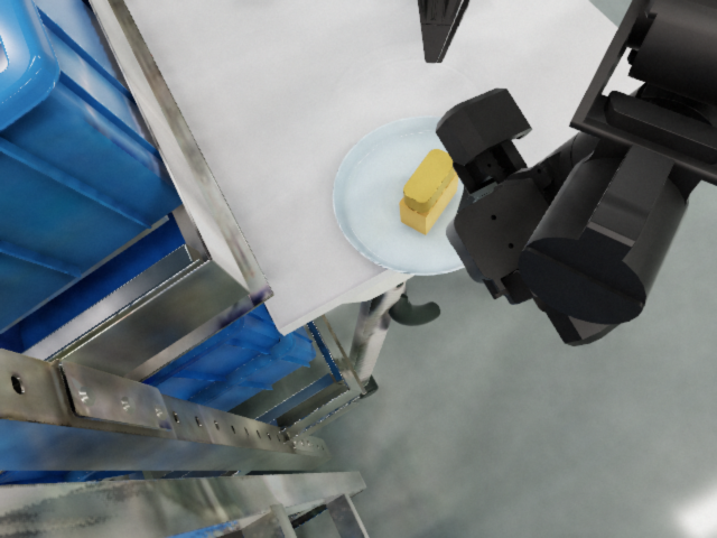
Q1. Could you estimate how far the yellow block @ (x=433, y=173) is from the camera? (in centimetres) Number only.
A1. 47.5

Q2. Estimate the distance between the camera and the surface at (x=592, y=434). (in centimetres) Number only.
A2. 111.9

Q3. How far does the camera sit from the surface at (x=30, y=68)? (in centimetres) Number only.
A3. 25.7

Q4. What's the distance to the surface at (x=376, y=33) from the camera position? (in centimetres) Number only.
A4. 63.3

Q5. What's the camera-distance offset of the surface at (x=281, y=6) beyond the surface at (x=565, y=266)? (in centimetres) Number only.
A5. 43.9

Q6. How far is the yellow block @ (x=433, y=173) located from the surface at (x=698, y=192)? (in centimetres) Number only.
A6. 113.2

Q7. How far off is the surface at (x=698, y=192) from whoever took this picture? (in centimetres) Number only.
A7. 128.5

